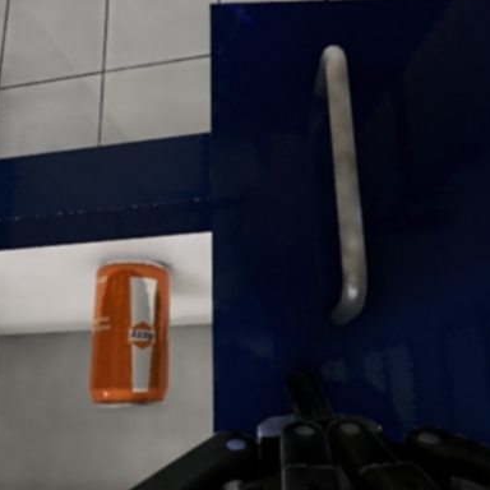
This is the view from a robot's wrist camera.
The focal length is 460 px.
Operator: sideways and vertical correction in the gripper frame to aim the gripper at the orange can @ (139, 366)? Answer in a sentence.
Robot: Aligning the claw with the orange can @ (139, 366) in the end effector's frame takes 8.4 cm left and 4.5 cm down.
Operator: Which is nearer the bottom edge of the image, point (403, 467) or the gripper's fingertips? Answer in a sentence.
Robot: Point (403, 467) is closer to the bottom edge than the gripper's fingertips.
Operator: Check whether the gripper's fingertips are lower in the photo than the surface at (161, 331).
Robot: Yes.
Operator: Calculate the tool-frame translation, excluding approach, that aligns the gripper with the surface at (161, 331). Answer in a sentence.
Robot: To line the gripper up with the surface at (161, 331) in its own frame, it should move 7.2 cm left and 2.6 cm down.
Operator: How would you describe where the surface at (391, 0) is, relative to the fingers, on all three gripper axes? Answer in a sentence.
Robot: The fingertips need to go 5.3 cm right, 16.2 cm up and 8.1 cm forward.
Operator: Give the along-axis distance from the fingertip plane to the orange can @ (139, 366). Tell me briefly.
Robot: About 14.6 cm.
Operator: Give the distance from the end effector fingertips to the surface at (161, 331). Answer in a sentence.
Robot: The fingertips are 18.5 cm from the surface at (161, 331).
